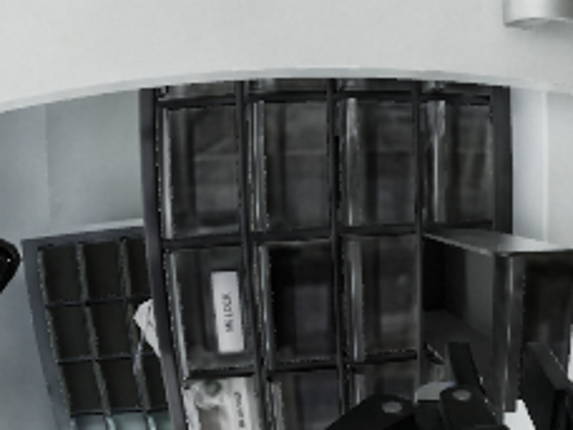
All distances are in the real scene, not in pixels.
Between pixel (546, 426) and pixel (526, 310), what's the distance? Use a full sentence.
The direct distance between pixel (546, 426) and pixel (526, 310) works out to 6.9 cm.
Report the depth value at pixel (380, 164). Use a full sentence.
The distance between the lens and pixel (380, 164) is 25.4 cm.
How far is pixel (23, 79) away from pixel (476, 416)? Use a full sentence.
As the crow flies, pixel (23, 79) to pixel (476, 416) is 20.7 cm.
Is pixel (526, 310) nearer to the camera than pixel (476, 416), or the other way round? Use a full sentence.
In the depth comparison of pixel (476, 416) and pixel (526, 310), the closer one is pixel (476, 416).
